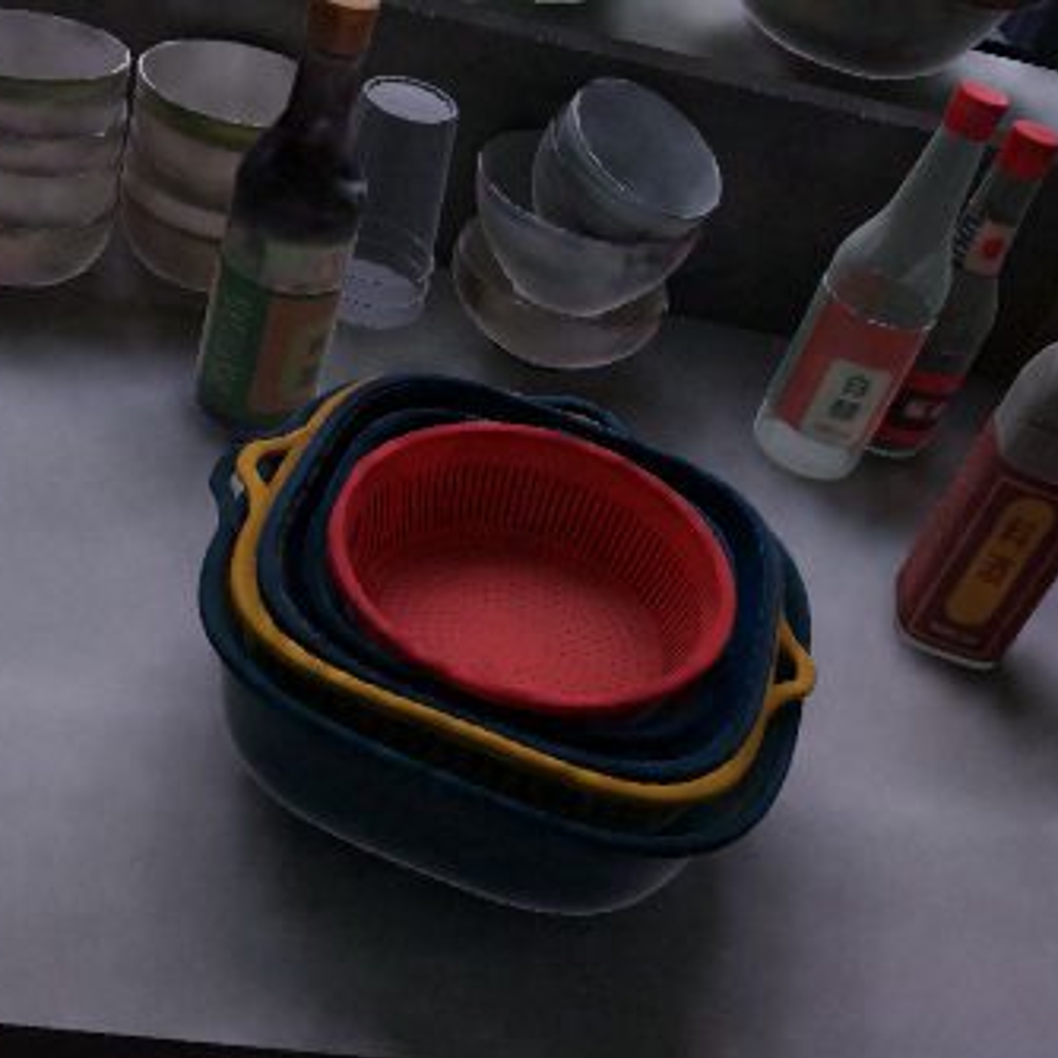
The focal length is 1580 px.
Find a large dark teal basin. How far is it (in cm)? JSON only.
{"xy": [521, 853], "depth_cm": 59.6}
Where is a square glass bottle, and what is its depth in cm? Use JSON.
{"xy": [1015, 511], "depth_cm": 80.1}
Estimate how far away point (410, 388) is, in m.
0.731
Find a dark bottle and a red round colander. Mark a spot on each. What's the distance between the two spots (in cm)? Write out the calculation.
Dark bottle: at (296, 270), depth ≈ 78.7 cm
Red round colander: at (454, 511), depth ≈ 73.1 cm
Gap in the image plane ≈ 14.5 cm
Depth gap = 78.7 - 73.1 = 5.6 cm
Straight-line distance = √(gap in the image plane² + depth gap²) = √(14.5² + 5.6²) = 15.5 cm
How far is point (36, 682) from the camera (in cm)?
68.8
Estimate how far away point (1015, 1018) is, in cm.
68.7
